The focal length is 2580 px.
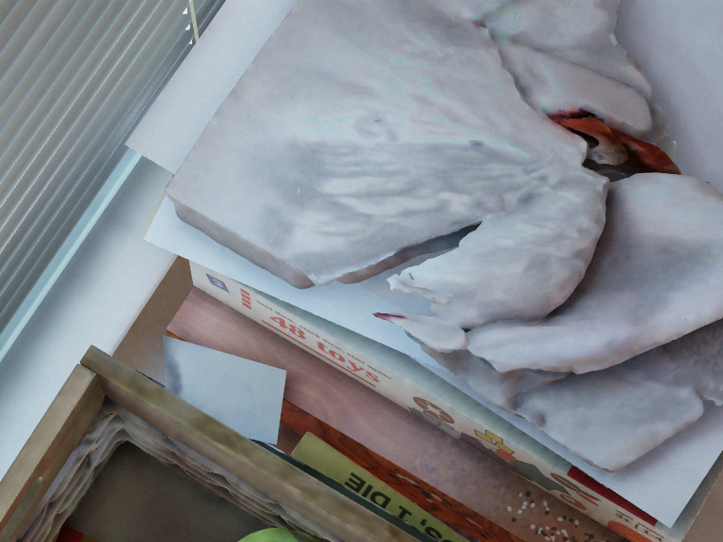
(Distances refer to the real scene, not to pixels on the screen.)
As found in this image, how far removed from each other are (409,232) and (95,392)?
6.28 inches

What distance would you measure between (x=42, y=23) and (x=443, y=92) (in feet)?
0.739

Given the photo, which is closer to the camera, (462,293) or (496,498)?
(462,293)

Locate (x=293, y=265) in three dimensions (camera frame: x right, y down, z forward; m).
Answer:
(-0.031, -0.002, 1.166)

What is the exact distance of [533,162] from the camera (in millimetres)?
1173

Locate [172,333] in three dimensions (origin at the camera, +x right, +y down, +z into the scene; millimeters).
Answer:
(-92, 31, 1261)

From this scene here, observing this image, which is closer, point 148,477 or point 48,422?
point 48,422

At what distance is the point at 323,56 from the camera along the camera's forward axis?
3.935 feet

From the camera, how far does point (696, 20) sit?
124.5cm

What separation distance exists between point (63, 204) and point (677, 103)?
11.60 inches

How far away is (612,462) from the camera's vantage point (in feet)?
3.835

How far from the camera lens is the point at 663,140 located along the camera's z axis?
122.0cm

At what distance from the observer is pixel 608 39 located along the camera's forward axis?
1223 mm

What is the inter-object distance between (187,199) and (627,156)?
20.1 centimetres

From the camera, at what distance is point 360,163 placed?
1176 mm

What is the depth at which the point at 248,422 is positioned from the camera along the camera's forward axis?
1.242 meters
